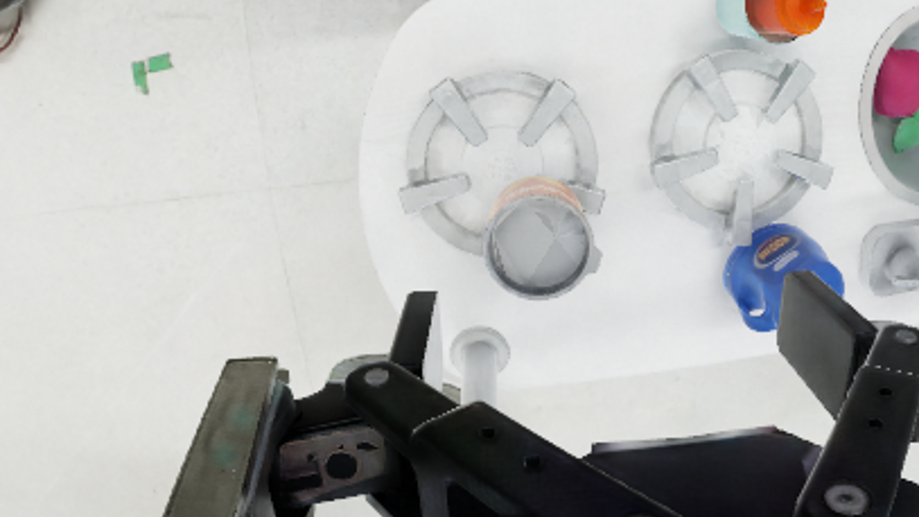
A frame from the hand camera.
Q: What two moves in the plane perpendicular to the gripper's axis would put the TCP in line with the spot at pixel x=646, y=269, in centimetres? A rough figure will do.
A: 8 centimetres to the right, then 11 centimetres down.
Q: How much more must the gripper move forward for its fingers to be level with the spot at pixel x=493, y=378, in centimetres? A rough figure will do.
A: About 24 centimetres.
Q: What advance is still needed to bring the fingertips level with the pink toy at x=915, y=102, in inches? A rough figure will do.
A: About 12 inches.
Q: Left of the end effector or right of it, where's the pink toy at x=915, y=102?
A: Right.
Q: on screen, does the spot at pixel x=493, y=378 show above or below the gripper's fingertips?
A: Below.
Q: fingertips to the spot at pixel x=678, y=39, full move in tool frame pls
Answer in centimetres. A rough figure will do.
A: 10 centimetres to the right, then 6 centimetres up, then 30 centimetres forward.
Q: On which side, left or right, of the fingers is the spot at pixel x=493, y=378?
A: Left.
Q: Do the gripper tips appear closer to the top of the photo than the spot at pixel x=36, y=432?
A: Yes.
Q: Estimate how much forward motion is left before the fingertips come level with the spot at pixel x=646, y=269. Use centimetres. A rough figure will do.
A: About 29 centimetres.
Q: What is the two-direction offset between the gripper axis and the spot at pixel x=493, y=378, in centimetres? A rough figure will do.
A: 3 centimetres to the left, then 17 centimetres down.
